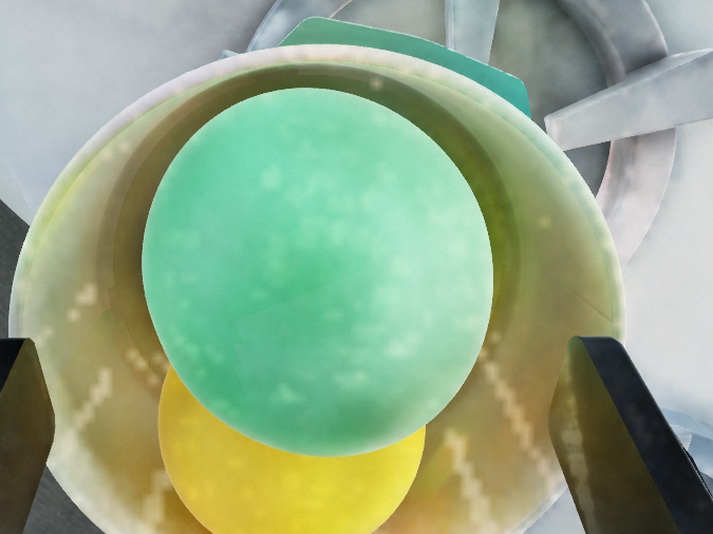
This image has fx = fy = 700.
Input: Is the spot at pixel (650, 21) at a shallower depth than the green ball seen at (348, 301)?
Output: no
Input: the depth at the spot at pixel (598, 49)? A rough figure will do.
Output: Close to 21 centimeters.
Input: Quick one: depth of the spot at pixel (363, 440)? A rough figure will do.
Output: 11 centimeters.
